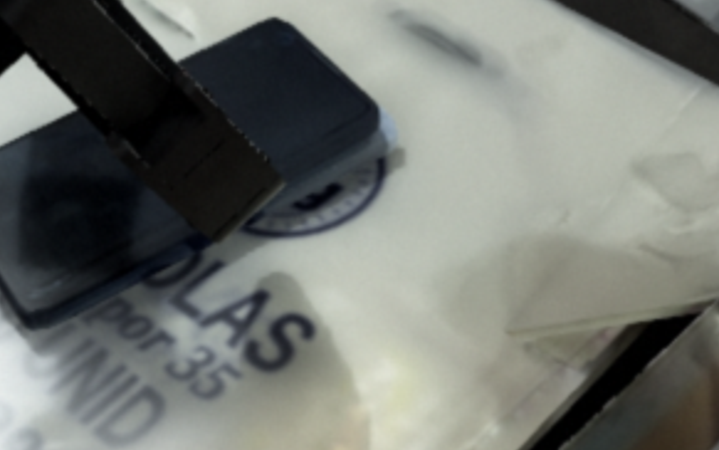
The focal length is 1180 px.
(1) Estimate, in the real 3D scene, the distance from the point at x=532, y=184 to the point at x=574, y=263.
Solution: They're about 4.3 cm apart.
(2) What's the z-distance of the point at x=574, y=263 from the camera?
Solution: Close to 38.2 cm.
(3) Roughly how far is the point at x=428, y=253 from the point at x=105, y=292 in the actual scene?
Solution: It's about 10.6 cm.
